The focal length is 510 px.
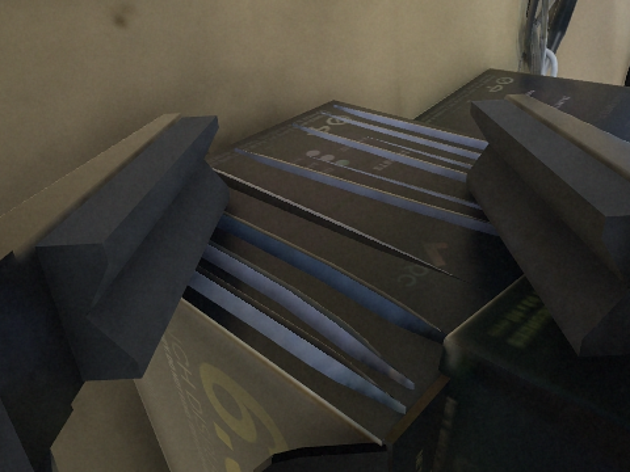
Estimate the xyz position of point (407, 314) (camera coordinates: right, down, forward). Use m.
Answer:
(0.015, 0.012, 0.081)

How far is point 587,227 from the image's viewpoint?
0.059 m

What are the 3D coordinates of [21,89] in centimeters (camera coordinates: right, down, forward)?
(-5.9, -3.0, 10.7)

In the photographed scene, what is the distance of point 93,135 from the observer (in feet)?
0.395

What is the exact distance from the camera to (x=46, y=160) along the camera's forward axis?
11.5 centimetres

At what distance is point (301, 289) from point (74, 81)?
0.069m

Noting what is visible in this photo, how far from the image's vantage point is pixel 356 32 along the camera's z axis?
17.2 cm

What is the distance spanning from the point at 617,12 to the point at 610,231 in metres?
0.394

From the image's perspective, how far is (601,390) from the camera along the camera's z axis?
6.1 cm

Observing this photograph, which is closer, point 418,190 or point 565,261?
point 565,261

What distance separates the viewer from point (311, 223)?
109mm

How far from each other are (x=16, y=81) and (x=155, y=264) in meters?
0.057

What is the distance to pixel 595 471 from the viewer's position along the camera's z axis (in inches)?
2.34

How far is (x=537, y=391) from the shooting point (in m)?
0.062

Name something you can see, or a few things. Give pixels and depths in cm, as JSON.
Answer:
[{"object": "grey cable", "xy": [534, 59], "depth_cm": 25.8}]

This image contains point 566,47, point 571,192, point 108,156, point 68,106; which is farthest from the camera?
point 566,47

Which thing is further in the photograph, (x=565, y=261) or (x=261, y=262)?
(x=261, y=262)
